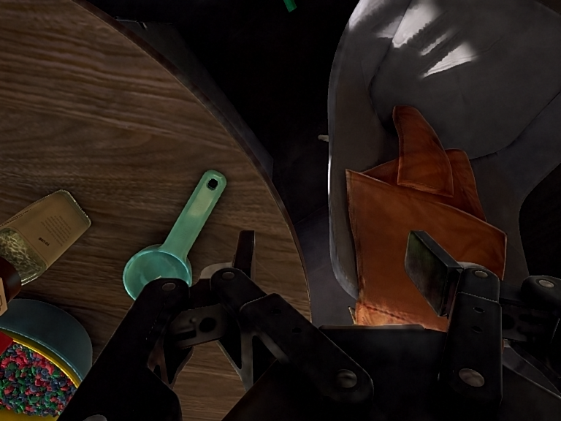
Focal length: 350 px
### What's the left-right separation from the fingertips to the yellow bowl at (14, 335)? Reply in plain English.
Measured left/right from the fingertips, the yellow bowl at (14, 335) sits 25.7 cm left.

### left or right for the blue bowl at (25, 314)
Reply in plain English.
Relative to my fingers, the blue bowl at (25, 314) is on my left.

### I'm trying to aim at the colored pebbles at (18, 366) — tell me the sideways and up/down shift. Reply in plain English.
The horizontal and vertical correction to target the colored pebbles at (18, 366) is 31.0 cm left and 22.7 cm down.

### In image space from the wrist cam, does the gripper go up or down toward point (70, 23)? Reply in plain English.
To aim directly at point (70, 23), the end effector must shift, in its own camera frame, up.

### how much left or right till im lined up with the bottle at (47, 221)
Reply in plain English.
The lateral offset of the bottle at (47, 221) from the gripper fingertips is 21.3 cm left.

### Sideways distance, fingertips to the teal measuring scoop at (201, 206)? Reply in plain English.
Lining my fingers up with the teal measuring scoop takes a sideways move of 9.1 cm left.

### Robot self-check: advance 20 cm in gripper direction; still short of the yellow bowl at (14, 335)?
no

### What's the approach distance from the fingertips to the teal measuring scoop? Reply in plain English.
Only counting the approach direction, the teal measuring scoop is forward of the fingertip plane by 14.2 cm.

